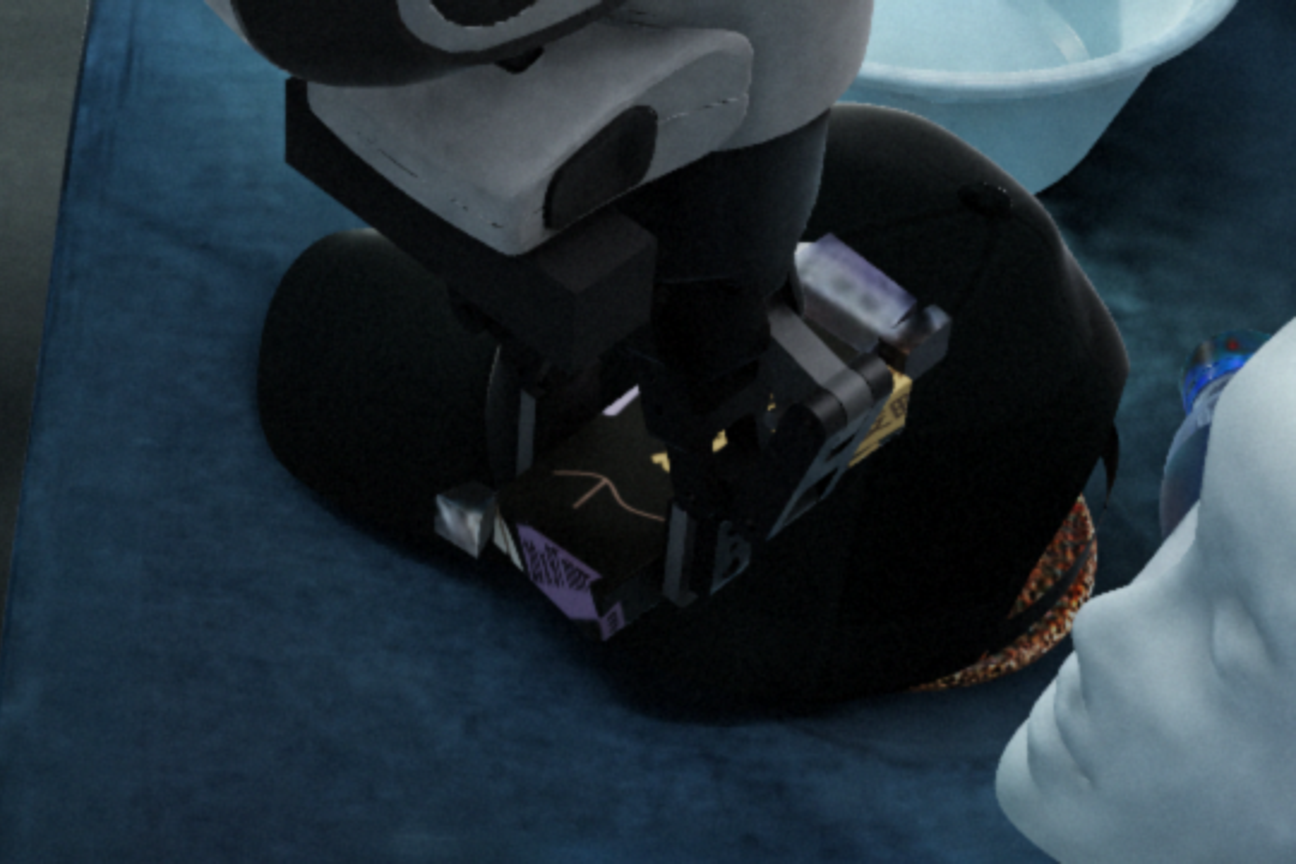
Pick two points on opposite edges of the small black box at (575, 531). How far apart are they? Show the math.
Actual size ≈ 4.8 cm
Edge pixels: (537, 461), (627, 623)
Apparent size = √((627 - 537)² + (623 - 461)²) = 185 px
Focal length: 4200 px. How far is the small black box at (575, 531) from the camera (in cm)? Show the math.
Distance = focal length · actual size / apparent size = 4200 · 4.8 / 185 = 109.0 cm
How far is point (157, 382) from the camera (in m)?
1.339
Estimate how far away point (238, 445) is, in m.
1.321
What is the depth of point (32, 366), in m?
2.512
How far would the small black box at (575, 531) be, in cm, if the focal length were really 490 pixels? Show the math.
Distance = focal length · actual size / apparent size = 490 · 4.8 / 185 = 12.7 cm
